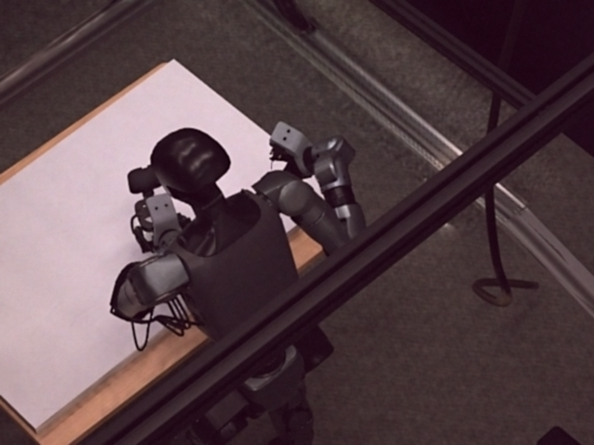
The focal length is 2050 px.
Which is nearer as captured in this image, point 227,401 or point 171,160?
point 171,160

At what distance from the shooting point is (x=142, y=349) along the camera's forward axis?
3785 millimetres

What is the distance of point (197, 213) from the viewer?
3554mm

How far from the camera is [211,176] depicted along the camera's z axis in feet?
11.331

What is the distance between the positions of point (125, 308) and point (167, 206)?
0.335 metres

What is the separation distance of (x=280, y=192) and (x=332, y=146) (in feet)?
0.793

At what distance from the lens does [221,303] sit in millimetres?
3598

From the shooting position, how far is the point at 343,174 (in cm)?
380.1

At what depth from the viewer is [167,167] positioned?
3.469 metres

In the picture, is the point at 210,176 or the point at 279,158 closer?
the point at 210,176

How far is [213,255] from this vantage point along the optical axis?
3547 mm

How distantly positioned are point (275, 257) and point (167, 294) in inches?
8.30

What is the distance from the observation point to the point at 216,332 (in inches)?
143.62

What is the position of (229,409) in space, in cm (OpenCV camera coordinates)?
(-12.6, 35.0, 382.8)

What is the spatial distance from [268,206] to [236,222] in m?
0.081

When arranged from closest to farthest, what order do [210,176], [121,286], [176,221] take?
1. [210,176]
2. [121,286]
3. [176,221]

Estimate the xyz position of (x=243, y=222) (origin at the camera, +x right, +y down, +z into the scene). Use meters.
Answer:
(-0.093, -0.001, 3.566)

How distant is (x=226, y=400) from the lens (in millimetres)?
3832

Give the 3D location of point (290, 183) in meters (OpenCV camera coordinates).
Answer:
(-0.012, -0.070, 3.634)

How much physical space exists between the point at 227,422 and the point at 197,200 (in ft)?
1.619

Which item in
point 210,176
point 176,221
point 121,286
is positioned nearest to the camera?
point 210,176

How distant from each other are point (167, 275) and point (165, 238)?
374 millimetres

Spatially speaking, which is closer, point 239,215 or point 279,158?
point 239,215
